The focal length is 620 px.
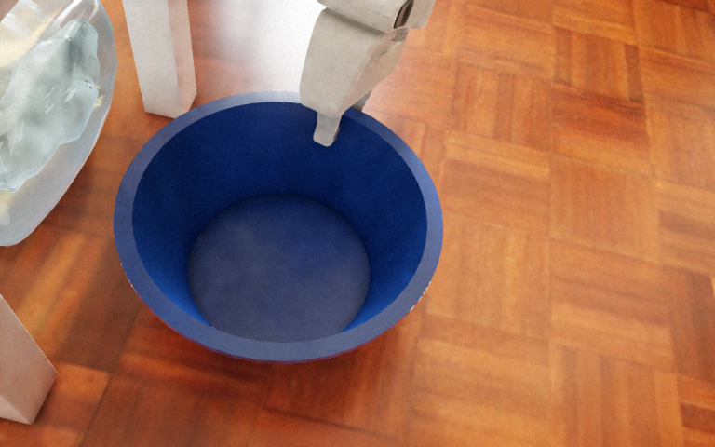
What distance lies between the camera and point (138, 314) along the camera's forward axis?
0.554 m

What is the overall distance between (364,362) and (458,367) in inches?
3.45

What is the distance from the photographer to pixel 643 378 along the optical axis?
1.927 ft

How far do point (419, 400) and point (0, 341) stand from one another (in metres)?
0.332

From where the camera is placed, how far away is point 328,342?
1.476 ft

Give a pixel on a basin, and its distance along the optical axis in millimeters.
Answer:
(357, 220), 623 millimeters

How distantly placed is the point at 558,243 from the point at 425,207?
20.8 centimetres

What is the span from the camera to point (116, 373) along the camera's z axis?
1.712 feet

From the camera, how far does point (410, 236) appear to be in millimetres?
546

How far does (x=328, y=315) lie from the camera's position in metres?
0.573

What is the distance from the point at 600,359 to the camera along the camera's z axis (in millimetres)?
592

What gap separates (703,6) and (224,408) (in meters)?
0.936

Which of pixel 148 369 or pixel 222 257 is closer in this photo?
pixel 148 369

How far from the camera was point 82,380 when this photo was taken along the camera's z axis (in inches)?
20.28

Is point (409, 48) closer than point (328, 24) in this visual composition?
No

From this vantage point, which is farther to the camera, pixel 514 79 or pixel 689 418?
pixel 514 79

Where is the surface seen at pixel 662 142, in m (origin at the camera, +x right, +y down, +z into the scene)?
(0.384, -0.102, 0.776)

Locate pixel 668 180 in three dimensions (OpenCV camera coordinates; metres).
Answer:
(0.375, -0.052, 0.741)
